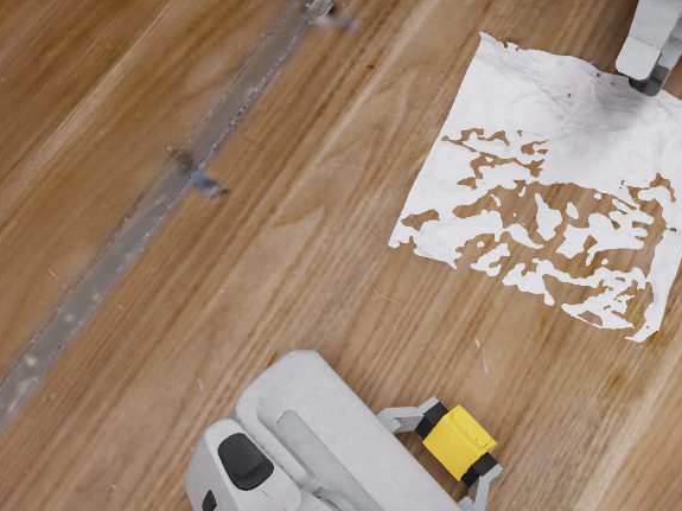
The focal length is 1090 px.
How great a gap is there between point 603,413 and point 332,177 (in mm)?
248

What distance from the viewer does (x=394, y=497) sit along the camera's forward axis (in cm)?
59.1

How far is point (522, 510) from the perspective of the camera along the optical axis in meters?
0.661

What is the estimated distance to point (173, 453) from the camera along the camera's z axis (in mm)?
693

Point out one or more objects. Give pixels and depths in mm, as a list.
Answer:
- white tissue paper (617, 117): 767 mm

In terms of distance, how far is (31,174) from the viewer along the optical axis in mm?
791

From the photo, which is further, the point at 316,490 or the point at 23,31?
the point at 23,31

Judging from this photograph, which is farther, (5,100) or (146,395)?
(5,100)

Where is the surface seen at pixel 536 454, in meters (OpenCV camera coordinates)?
(0.122, 0.125, 0.676)

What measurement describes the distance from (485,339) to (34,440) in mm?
298

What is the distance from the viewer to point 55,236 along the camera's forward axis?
768 mm

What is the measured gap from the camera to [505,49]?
811 millimetres

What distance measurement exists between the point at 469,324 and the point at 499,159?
12.8 centimetres

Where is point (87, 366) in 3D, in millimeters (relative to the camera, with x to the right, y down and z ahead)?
(-167, 73, 723)

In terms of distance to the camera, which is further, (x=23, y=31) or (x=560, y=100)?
(x=23, y=31)

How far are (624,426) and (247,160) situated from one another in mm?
319

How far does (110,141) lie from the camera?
79.9cm

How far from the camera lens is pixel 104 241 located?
0.763 metres
